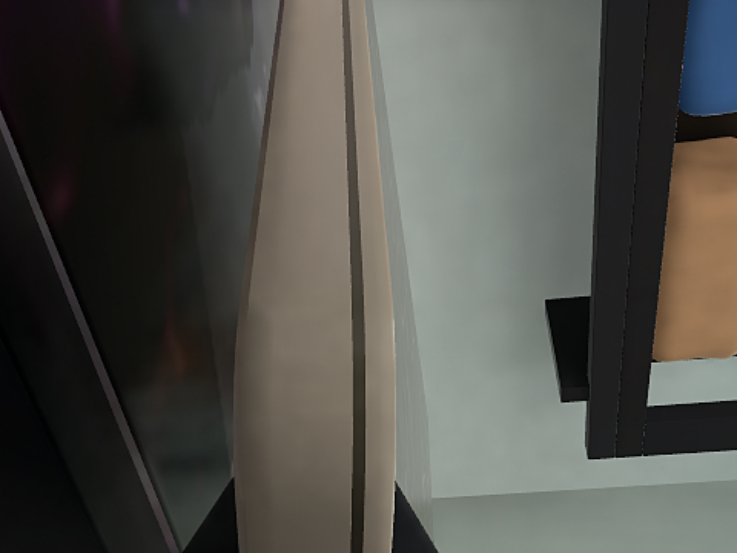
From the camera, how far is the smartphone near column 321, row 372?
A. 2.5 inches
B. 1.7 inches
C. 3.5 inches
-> A.
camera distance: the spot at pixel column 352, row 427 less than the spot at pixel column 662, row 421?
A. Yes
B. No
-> A.
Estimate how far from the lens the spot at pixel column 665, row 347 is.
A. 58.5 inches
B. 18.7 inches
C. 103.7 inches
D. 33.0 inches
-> D.
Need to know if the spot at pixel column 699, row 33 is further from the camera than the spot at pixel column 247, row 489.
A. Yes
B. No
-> A.
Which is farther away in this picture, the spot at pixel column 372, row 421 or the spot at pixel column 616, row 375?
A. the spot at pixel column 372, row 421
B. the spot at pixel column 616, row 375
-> B.
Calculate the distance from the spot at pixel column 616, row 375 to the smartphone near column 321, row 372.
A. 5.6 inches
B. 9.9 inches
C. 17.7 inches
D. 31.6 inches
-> D.
